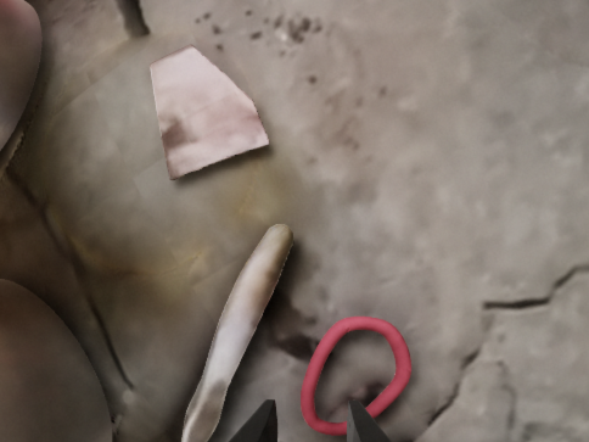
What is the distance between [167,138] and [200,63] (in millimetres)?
29

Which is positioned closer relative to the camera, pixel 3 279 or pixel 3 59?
pixel 3 59

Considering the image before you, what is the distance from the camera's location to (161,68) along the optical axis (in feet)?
0.373

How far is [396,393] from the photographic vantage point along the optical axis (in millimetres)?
112

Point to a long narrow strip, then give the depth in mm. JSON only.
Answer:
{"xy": [228, 336], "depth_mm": 110}

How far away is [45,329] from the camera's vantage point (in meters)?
0.103

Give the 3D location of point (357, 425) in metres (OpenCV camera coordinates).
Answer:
(0.015, 0.051, 0.075)

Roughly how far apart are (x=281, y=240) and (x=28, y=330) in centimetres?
9.6

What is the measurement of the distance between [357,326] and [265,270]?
36 millimetres

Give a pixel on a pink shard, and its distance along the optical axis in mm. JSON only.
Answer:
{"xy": [224, 130], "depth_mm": 115}

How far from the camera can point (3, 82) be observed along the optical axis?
0.096 metres

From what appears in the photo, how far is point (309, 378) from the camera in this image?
0.378 feet

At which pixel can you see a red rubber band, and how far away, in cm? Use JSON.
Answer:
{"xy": [308, 413], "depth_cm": 11.4}

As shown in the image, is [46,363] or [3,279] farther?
[3,279]

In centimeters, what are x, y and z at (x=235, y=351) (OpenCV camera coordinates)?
(-2.0, 4.3, 11.1)

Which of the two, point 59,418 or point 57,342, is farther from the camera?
point 57,342

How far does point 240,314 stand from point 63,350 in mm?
71

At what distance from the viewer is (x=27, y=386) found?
77 mm

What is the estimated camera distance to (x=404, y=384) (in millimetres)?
111

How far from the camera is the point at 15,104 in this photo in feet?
0.353
